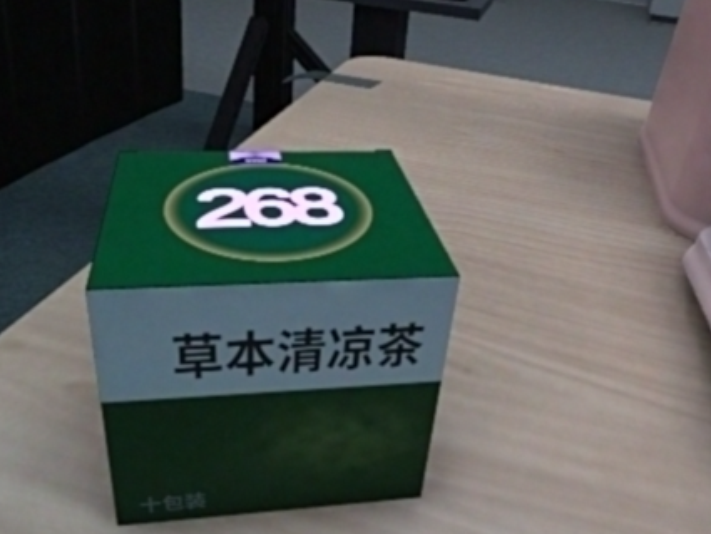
The camera sees the square box at [219, 305] at a depth of 16 cm.
Seen from the camera, the surface at [348, 307] lies at a depth of 17 cm.
The surface at [348, 307] lies at a distance from the square box at [219, 305] of about 3 cm.
